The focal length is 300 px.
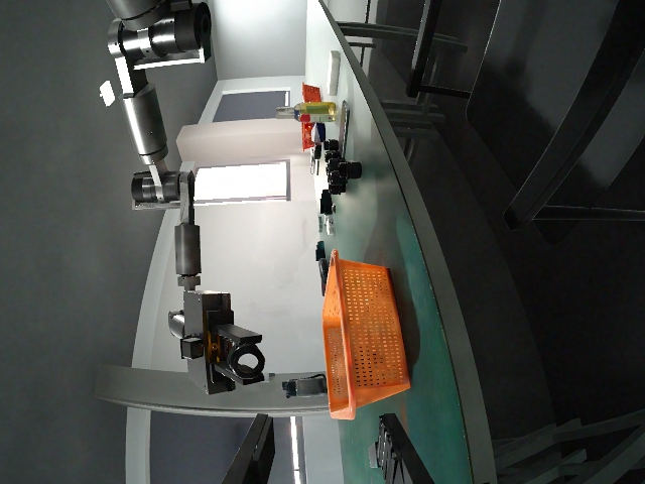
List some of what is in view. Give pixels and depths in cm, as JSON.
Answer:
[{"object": "black phone", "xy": [345, 118], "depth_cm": 75.7}, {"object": "white case", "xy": [335, 64], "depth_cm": 83.3}, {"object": "orange plastic basket", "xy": [375, 300], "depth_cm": 43.8}, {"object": "clear bottle", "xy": [305, 113], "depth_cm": 95.8}]

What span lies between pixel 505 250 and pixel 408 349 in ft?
3.359

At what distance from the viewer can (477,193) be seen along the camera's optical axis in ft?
4.460

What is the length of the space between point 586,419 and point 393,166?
3.427ft

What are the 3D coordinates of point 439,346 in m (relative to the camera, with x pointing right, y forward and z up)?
(0.128, 0.301, -0.114)

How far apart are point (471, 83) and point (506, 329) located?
1.202 meters

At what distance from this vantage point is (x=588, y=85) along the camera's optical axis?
0.186 m

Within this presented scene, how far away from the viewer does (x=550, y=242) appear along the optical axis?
438 mm

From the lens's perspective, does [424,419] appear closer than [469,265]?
Yes

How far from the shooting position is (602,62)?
0.159m

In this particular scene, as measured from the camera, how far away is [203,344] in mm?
359

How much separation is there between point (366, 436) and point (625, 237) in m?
0.901

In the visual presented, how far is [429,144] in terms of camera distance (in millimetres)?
1851

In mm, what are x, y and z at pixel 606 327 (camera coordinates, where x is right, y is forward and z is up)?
(855, 601, -257)

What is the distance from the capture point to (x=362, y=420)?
705mm

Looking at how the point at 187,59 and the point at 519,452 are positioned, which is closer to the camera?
the point at 187,59

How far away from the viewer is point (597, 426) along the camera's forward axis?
45.4 cm

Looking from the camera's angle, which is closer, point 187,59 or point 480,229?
point 187,59
